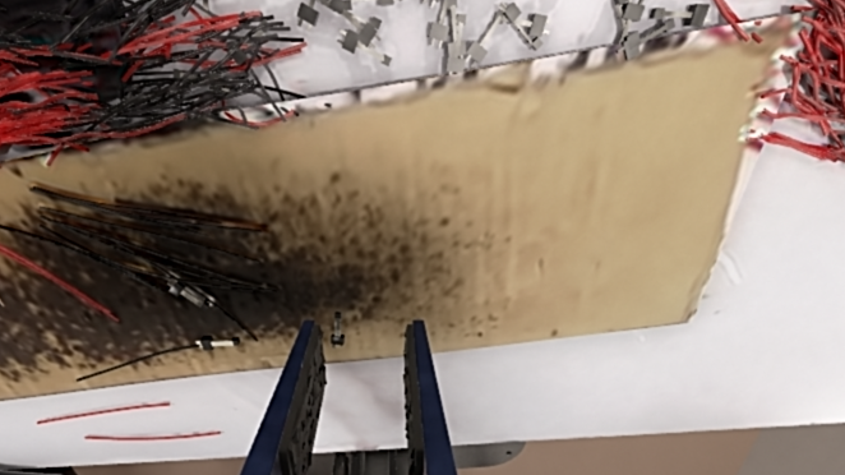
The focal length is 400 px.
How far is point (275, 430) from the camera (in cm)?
9.4
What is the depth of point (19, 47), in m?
0.13
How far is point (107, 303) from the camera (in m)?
0.17
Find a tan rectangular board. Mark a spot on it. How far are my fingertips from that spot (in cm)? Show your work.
Where the fingertips would meet: at (363, 355), depth ≈ 14.0 cm
Tan rectangular board: at (471, 254), depth ≈ 16.4 cm
Forward = object depth − fingertip depth = 16.4 − 14.0 = 2.4 cm
Right of the fingertips ≈ 4.3 cm
Down from the fingertips ≈ -3.6 cm
Total distance = √(forward² + right² + down²) = √(2.4² + 4.3² + (-3.6)²) = 6.1 cm
